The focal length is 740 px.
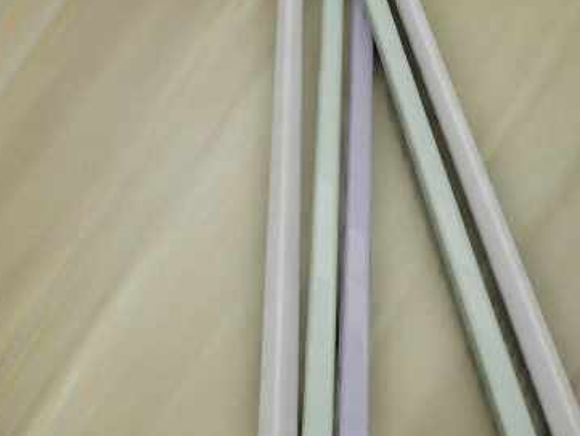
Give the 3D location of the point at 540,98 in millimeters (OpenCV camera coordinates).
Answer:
(67, -32, 200)

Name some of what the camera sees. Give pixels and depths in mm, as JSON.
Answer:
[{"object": "purple chopstick", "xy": [359, 366], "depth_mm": 180}, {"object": "green chopstick", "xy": [322, 311], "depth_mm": 183}]

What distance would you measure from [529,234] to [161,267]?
0.317 feet

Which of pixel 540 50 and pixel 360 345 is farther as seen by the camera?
pixel 540 50

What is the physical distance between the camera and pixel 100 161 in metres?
0.199

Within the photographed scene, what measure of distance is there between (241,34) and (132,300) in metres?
0.077

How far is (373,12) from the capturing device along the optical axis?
7.60 inches

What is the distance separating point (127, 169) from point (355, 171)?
0.061 metres

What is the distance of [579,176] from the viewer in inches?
7.73

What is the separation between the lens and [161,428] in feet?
0.610

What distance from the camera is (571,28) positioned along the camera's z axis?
20.4 centimetres

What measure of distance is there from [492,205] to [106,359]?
0.346 ft

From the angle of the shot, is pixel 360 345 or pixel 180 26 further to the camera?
pixel 180 26

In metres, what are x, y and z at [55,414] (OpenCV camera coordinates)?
(-0.060, 0.050, 0.187)

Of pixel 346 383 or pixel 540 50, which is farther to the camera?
pixel 540 50

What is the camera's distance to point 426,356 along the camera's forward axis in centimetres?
18.8

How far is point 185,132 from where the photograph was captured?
0.656 feet

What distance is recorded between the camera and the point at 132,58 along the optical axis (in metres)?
0.204
